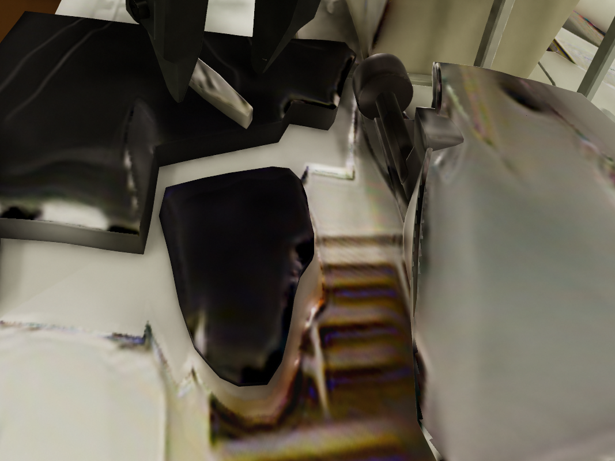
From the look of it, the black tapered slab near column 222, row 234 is 14 centimetres from the camera.
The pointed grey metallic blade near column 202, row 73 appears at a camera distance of 17 centimetres.
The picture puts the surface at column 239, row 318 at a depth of 12 centimetres.
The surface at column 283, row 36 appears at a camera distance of 15 centimetres.
